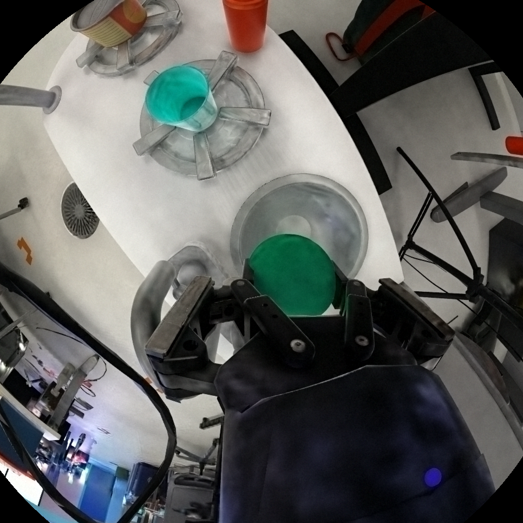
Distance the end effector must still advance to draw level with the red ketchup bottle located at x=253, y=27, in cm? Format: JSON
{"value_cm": 3.0}
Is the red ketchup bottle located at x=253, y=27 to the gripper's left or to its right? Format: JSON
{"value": "left"}
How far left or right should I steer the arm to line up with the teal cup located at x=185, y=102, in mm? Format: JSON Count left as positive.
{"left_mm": 93}
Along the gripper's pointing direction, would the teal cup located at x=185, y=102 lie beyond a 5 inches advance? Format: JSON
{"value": false}
